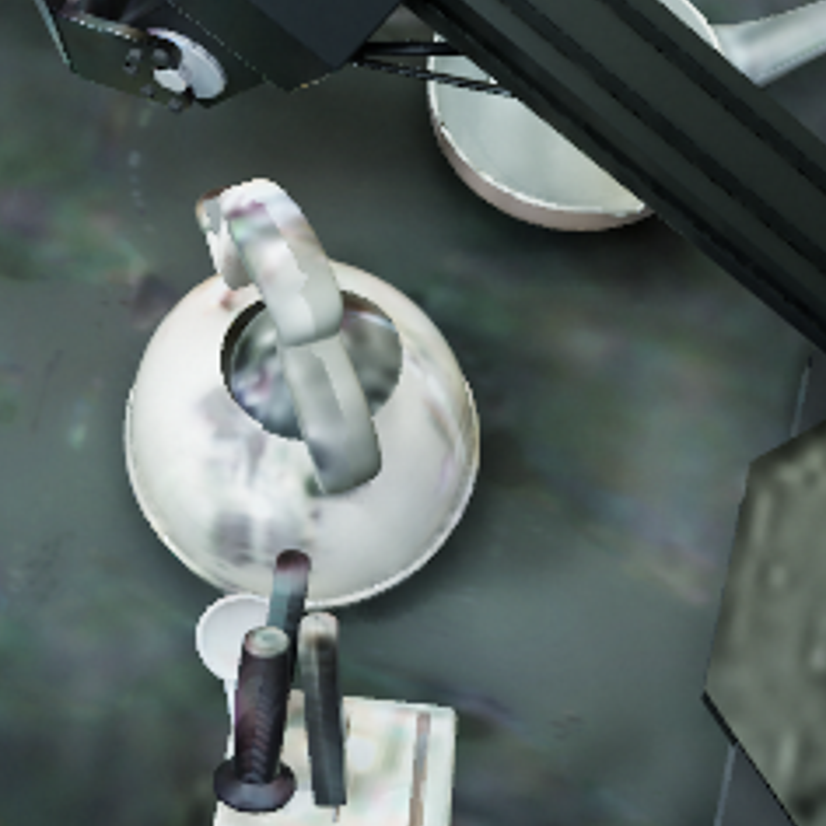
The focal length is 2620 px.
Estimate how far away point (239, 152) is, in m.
1.007
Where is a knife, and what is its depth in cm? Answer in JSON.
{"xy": [330, 726], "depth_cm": 74.3}
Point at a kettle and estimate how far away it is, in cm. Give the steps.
Position in the image: (208, 460)
Edge pixels: (164, 318), (437, 552)
Size in pixels = √((437 - 164)² + (552 - 318)²) = 360 px
Real size ≈ 12.4 cm
Depth = focal length · real size / size in pixels = 2620 · 12.4 / 360 = 90.2 cm
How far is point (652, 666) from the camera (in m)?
0.915
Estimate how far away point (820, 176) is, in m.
0.711
